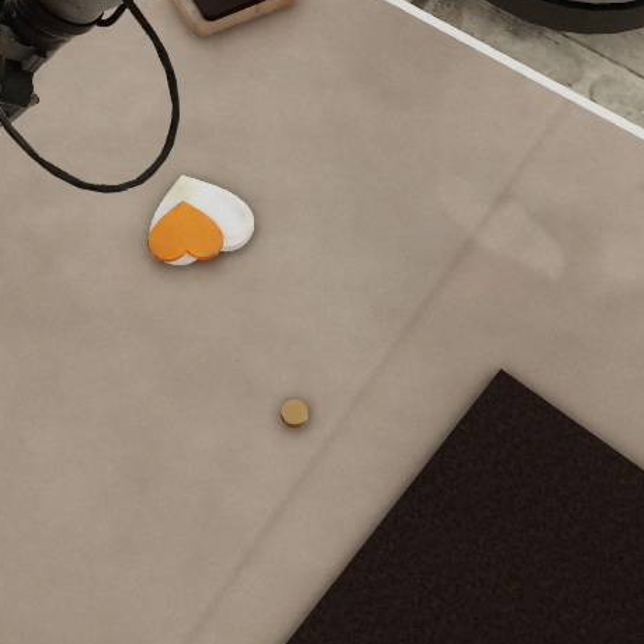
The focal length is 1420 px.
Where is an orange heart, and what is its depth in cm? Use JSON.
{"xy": [199, 240], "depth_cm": 115.2}
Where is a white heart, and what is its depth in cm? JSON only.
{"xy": [187, 188], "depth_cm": 118.5}
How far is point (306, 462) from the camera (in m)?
1.064
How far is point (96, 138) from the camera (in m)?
1.223
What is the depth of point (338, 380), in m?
1.100
